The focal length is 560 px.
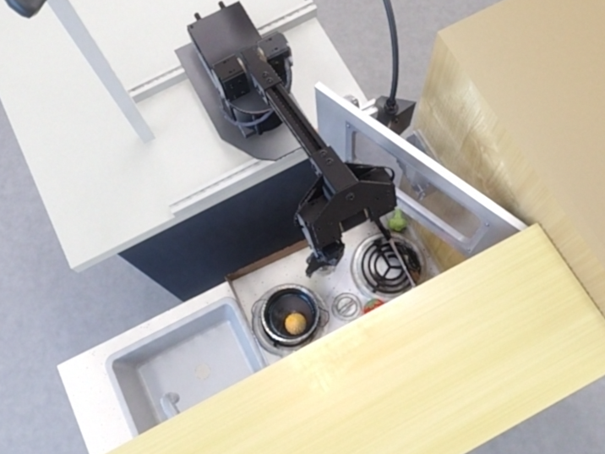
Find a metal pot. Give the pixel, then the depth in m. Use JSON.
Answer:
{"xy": [275, 317], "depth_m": 0.975}

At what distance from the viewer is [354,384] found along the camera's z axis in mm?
546

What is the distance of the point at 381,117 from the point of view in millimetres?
830

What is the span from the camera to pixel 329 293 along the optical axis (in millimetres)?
1002

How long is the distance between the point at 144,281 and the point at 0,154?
676 millimetres

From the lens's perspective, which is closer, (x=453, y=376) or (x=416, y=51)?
(x=453, y=376)

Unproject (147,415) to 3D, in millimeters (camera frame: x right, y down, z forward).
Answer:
(-280, 341, 988)

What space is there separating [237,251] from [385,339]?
82.9 cm

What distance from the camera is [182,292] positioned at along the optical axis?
141.8 centimetres

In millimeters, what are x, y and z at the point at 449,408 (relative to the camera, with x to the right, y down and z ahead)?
(143, 177, 533)

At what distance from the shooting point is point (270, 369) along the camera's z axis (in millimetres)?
557

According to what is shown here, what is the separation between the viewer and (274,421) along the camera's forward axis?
0.539 m

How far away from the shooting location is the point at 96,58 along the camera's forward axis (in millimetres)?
666

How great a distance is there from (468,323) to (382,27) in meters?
1.561

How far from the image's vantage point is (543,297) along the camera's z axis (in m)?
0.563

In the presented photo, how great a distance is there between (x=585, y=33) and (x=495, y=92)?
121 millimetres

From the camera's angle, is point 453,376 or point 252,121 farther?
point 252,121

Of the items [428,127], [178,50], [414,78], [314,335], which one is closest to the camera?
[428,127]
